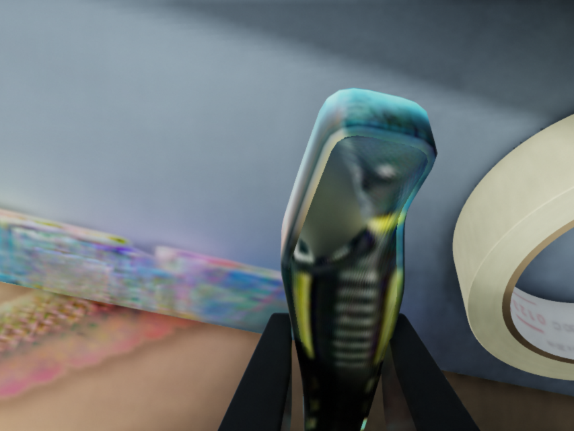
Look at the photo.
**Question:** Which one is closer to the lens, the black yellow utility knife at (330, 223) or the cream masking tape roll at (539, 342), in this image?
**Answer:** the black yellow utility knife

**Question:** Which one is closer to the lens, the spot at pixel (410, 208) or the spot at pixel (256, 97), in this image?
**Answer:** the spot at pixel (256, 97)

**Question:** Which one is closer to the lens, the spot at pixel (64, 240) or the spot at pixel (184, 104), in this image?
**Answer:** the spot at pixel (184, 104)

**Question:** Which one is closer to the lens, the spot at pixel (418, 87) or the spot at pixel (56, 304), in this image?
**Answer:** the spot at pixel (418, 87)

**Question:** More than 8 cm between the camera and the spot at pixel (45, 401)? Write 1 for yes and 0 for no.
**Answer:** 1

